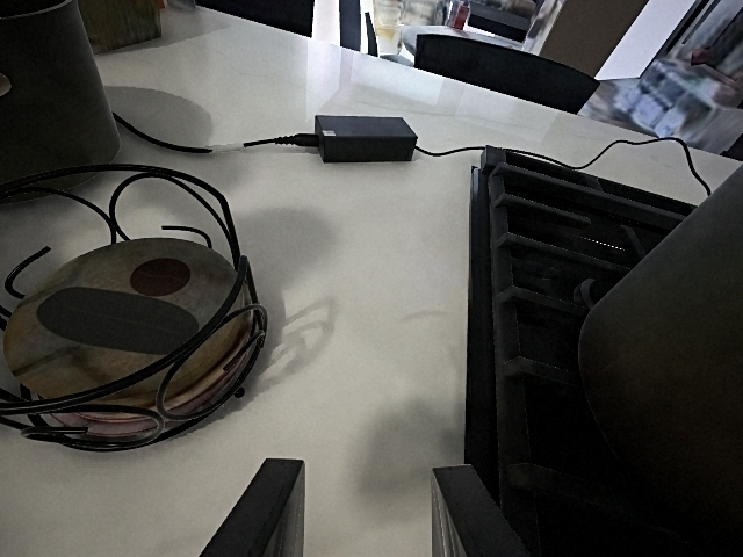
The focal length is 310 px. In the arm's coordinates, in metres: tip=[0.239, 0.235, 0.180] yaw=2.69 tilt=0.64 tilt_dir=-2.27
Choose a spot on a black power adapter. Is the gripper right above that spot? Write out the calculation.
Black power adapter: at (376, 136)
Going straight down, the gripper lands at: (327, 526)
Gap right in the picture ≈ 0.021 m
Gap up in the picture ≈ 0.327 m
Picture right, in the arm's axes = (cos(yaw), sin(yaw)) = (cos(2.69), sin(2.69)) = (-0.900, 0.436)
Picture up, in the arm's axes = (-sin(yaw), cos(yaw)) = (-0.436, -0.900)
Move = gap right · picture right + gap up · picture up = 0.021 · (-0.900, 0.436) + 0.327 · (-0.436, -0.900) = (-0.161, -0.285) m
New position = tip + move = (0.239, 0.235) + (-0.161, -0.285) = (0.078, -0.050) m
Distance to move = √((-0.161)² + (-0.285)²) = 0.327 m
Lined up (within 0.02 m)? 0.327 ≥ 0.02, so no
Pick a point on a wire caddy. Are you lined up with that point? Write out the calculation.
Wire caddy: at (210, 327)
Going straight down, the gripper lands at: (327, 526)
Gap right in the picture ≈ -0.051 m
Gap up in the picture ≈ 0.053 m
Picture right, in the arm's axes = (cos(yaw), sin(yaw)) = (cos(2.69), sin(2.69)) = (-0.900, 0.436)
Picture up, in the arm's axes = (-sin(yaw), cos(yaw)) = (-0.436, -0.900)
Move = gap right · picture right + gap up · picture up = -0.051 · (-0.900, 0.436) + 0.053 · (-0.436, -0.900) = (0.023, -0.070) m
New position = tip + move = (0.239, 0.235) + (0.023, -0.070) = (0.262, 0.165) m
Distance to move = √(0.023² + (-0.070)²) = 0.074 m
Lined up (within 0.02 m)? 0.074 ≥ 0.02, so no
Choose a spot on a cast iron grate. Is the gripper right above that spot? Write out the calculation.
Cast iron grate: at (540, 484)
Going straight down, the gripper lands at: (327, 526)
Gap right in the picture ≈ 0.093 m
Gap up in the picture ≈ 0.014 m
Picture right, in the arm's axes = (cos(yaw), sin(yaw)) = (cos(2.69), sin(2.69)) = (-0.900, 0.436)
Picture up, in the arm's axes = (-sin(yaw), cos(yaw)) = (-0.436, -0.900)
Move = gap right · picture right + gap up · picture up = 0.093 · (-0.900, 0.436) + 0.014 · (-0.436, -0.900) = (-0.090, 0.028) m
New position = tip + move = (0.239, 0.235) + (-0.090, 0.028) = (0.149, 0.263) m
Distance to move = √((-0.090)² + 0.028²) = 0.094 m
Lined up (within 0.02 m)? 0.094 ≥ 0.02, so no
